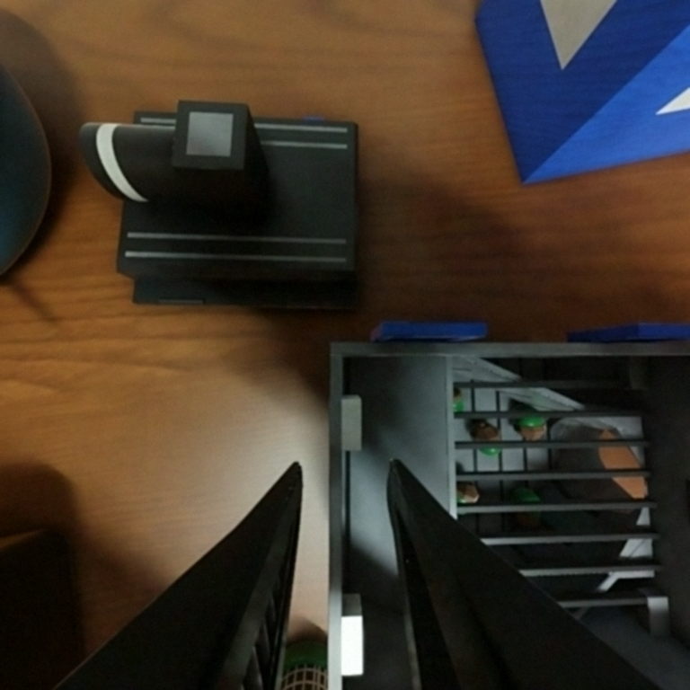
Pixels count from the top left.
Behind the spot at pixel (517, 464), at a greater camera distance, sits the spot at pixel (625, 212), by 0.032 meters.
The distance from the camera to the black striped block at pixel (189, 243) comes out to 0.128 meters.
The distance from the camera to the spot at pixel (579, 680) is 0.026 meters.
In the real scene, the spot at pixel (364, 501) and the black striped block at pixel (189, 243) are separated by 0.162 meters, point to point.
